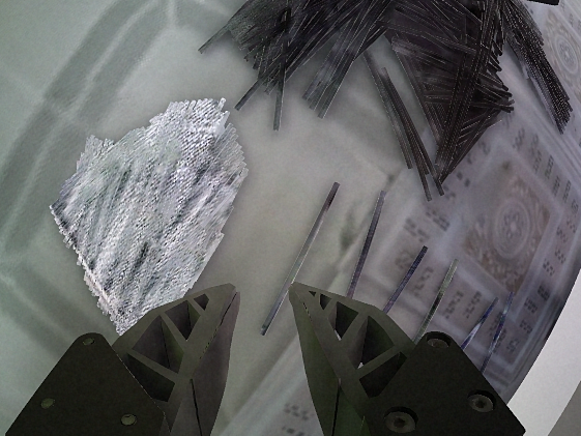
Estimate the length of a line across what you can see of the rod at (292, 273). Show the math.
Actual span: about 11.6 cm
Edge pixels: (262, 334), (337, 183)
Span in the image = sqrt((337 - 262)^2 + (334 - 183)^2) = 169 px
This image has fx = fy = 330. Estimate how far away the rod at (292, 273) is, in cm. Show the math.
Distance = focal length * actual span / span in the image = 330 * 11.6 / 169 = 22.7 cm
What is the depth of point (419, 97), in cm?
22.7
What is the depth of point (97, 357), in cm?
5.2
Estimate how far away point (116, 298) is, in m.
0.203
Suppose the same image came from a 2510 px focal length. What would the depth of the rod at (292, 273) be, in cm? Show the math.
Distance = focal length * actual span / span in the image = 2510 * 11.6 / 169 = 172.3 cm
